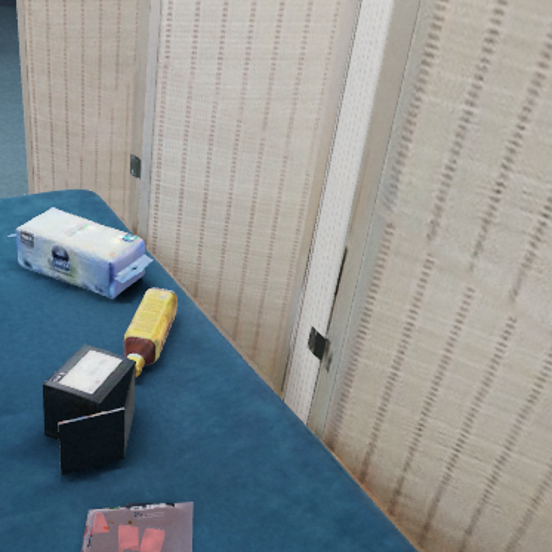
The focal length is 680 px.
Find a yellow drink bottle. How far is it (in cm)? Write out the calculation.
Location: (163, 310)
Endpoints: (133, 318), (168, 332)
Apparent size = sqrt((168 - 133)^2 + (332 - 318)^2) = 38 px
Real size ≈ 6.5 cm
Depth = focal length * real size / apparent size = 680 * 6.5 / 38 = 116.3 cm
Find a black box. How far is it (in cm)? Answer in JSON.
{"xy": [82, 426], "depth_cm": 87.6}
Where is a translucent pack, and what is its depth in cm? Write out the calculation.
Location: (162, 527)
Endpoints: (81, 543), (192, 543)
Apparent size = 192 - 81 = 111 px
Real size ≈ 13.3 cm
Depth = focal length * real size / apparent size = 680 * 13.3 / 111 = 81.5 cm
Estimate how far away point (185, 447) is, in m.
0.984
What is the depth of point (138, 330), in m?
1.101
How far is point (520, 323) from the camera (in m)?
0.909
